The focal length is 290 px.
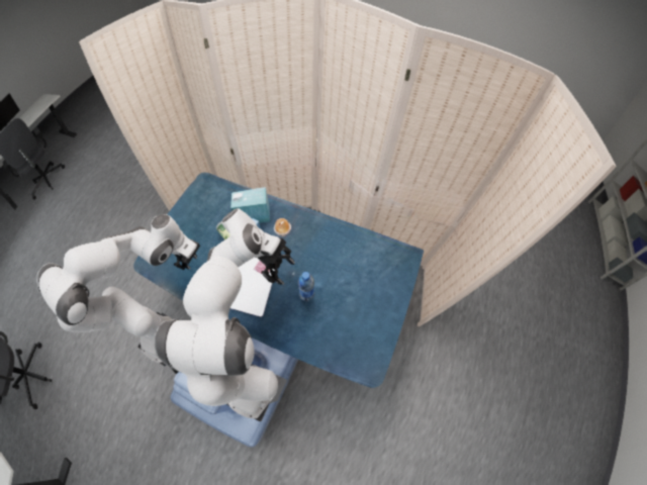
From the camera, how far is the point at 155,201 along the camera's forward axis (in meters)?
2.427

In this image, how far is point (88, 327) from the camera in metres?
0.647

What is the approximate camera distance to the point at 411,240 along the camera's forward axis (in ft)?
6.274

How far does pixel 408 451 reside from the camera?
1.536 metres

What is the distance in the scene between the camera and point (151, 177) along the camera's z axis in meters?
1.805

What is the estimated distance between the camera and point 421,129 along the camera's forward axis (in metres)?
1.116

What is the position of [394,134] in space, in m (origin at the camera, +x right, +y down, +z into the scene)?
(0.308, -0.465, 1.162)

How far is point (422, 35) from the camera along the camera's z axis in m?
0.754

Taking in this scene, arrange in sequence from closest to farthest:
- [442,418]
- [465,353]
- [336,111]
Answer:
[336,111] < [442,418] < [465,353]

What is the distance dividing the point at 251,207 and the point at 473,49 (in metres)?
1.171

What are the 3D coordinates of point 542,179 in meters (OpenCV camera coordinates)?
(0.803, -0.232, 0.830)

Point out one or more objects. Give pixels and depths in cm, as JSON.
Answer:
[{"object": "clear bottle", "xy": [307, 295], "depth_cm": 120.5}]

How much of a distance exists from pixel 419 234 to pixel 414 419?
4.184 feet

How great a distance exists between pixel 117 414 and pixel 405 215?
2502 millimetres

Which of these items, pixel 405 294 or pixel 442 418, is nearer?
pixel 405 294

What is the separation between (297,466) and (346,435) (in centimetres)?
38.5

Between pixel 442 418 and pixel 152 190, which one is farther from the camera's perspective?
pixel 152 190

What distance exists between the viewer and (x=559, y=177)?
0.727 m
